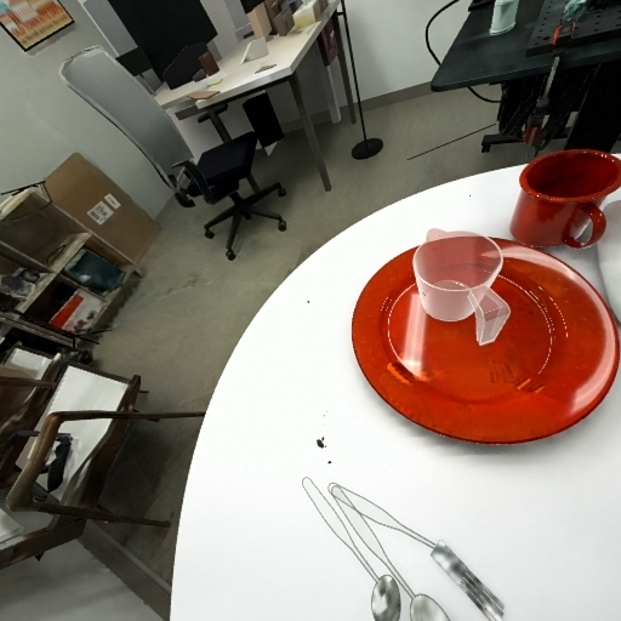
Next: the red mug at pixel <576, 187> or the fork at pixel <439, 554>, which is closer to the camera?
the fork

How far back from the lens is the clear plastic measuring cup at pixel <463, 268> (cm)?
around 32.2 centimeters

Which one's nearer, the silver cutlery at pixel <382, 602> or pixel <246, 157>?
the silver cutlery at pixel <382, 602>

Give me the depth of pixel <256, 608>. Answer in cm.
around 25.8 centimeters

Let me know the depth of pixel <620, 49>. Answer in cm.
around 40.1 centimeters

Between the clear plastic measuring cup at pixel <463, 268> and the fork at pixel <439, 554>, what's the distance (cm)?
around 29.6 centimeters

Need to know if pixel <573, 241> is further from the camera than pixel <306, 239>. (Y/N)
N

